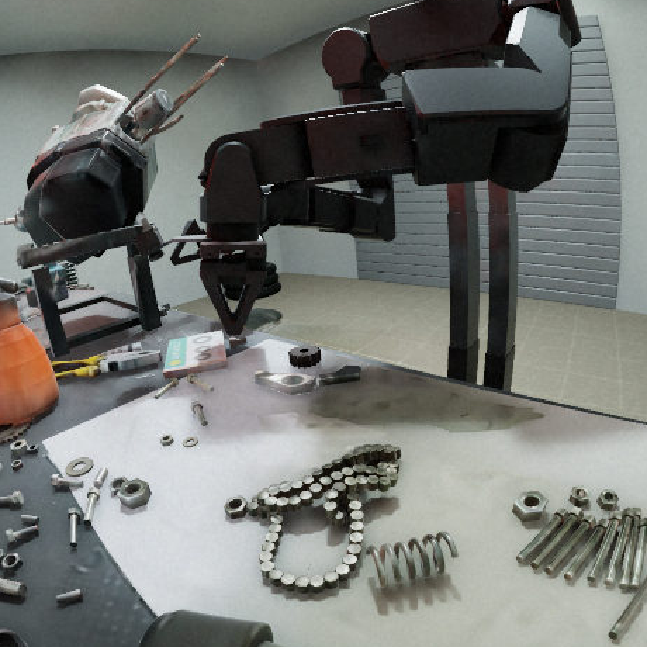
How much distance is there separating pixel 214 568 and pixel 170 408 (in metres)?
0.183

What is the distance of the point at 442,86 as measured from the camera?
32.3cm

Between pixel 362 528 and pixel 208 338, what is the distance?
0.336 metres

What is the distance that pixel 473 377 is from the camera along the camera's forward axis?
0.942 meters

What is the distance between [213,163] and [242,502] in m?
0.298

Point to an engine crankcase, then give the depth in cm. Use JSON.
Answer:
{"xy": [76, 220], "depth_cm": 47.6}

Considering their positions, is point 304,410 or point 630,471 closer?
point 630,471

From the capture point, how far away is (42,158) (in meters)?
0.457

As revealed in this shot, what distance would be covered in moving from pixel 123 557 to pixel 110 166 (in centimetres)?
48.9

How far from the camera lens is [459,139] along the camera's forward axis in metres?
0.331

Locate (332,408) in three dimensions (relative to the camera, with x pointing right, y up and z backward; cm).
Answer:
(0.7, -6.6, -30.7)

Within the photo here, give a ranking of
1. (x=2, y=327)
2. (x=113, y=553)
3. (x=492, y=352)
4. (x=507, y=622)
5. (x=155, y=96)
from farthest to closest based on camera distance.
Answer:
(x=492, y=352) > (x=155, y=96) > (x=2, y=327) > (x=113, y=553) > (x=507, y=622)

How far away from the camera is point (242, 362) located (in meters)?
0.408

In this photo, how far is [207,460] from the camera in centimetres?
25.2

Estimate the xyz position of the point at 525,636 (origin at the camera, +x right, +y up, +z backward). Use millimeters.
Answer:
(84, -125, -113)

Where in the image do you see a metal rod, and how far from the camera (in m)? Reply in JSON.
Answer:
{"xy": [639, 597], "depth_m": 0.106}

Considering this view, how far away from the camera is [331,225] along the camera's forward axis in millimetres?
738

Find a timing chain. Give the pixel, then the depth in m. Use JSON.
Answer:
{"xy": [273, 500], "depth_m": 0.197}

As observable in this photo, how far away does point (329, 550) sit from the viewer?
0.576 feet

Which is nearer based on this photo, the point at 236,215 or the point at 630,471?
the point at 630,471

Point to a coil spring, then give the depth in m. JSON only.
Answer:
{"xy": [425, 568], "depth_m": 0.144}
